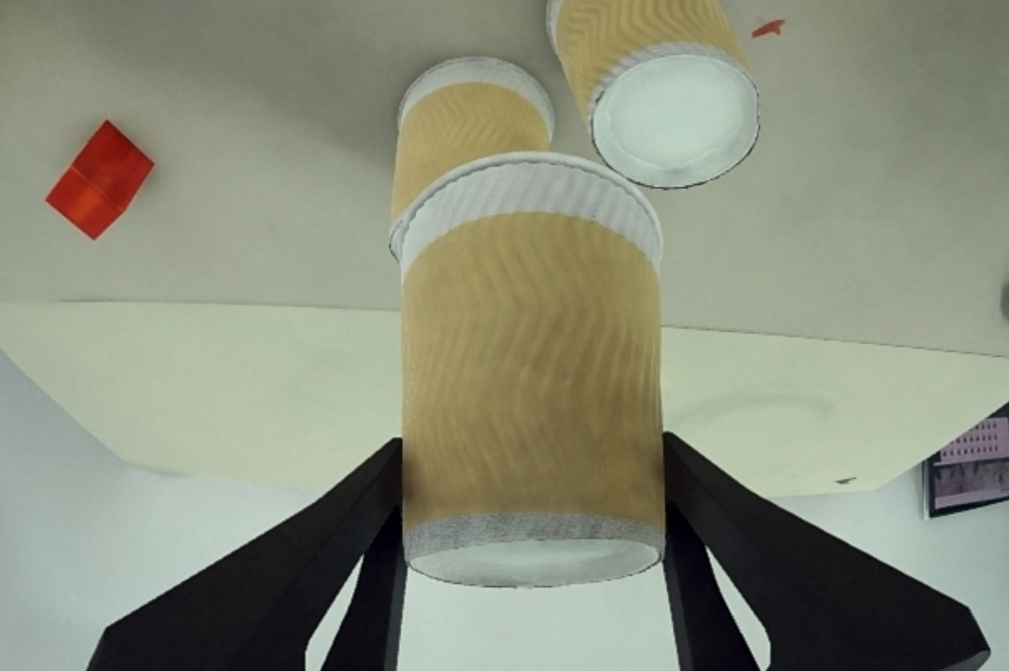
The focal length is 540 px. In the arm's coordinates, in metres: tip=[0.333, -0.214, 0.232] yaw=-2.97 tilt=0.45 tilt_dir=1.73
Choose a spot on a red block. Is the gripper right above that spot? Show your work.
Red block: at (82, 186)
Where the gripper would land: (526, 66)
Error right in the picture ≈ -0.217 m
Error up in the picture ≈ -0.007 m
Picture right, in the arm's axes = (cos(yaw), sin(yaw)) = (cos(-2.97), sin(-2.97)) = (-0.985, -0.171)
Picture up, in the arm's axes = (-sin(yaw), cos(yaw)) = (0.171, -0.985)
Move = error right * picture right + error up * picture up = -0.217 * (-0.985, -0.171) + (-0.007) * (0.171, -0.985) = (0.213, 0.044) m
Target = tip + move = (0.333, -0.214) + (0.213, 0.044) = (0.546, -0.170) m
Length of the move = sqrt(0.213^2 + 0.044^2) = 0.217 m
Lined up (within 0.02 m)? 0.217 >= 0.02, so no
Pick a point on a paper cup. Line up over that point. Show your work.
Paper cup: at (647, 90)
Where the gripper would land: (526, 66)
Error right in the picture ≈ 0.034 m
Error up in the picture ≈ 0.033 m, after correcting for the viewing angle (in raw pixels, the point is below the landing spot)
Picture right, in the arm's axes = (cos(yaw), sin(yaw)) = (cos(-2.97), sin(-2.97)) = (-0.985, -0.171)
Picture up, in the arm's axes = (-sin(yaw), cos(yaw)) = (0.171, -0.985)
Move = error right * picture right + error up * picture up = 0.034 * (-0.985, -0.171) + 0.033 * (0.171, -0.985) = (-0.028, -0.038) m
Target = tip + move = (0.333, -0.214) + (-0.028, -0.038) = (0.305, -0.252) m
Length of the move = sqrt((-0.028)^2 + (-0.038)^2) = 0.047 m
Lined up already (within 0.02 m)? 0.047 >= 0.02, so no
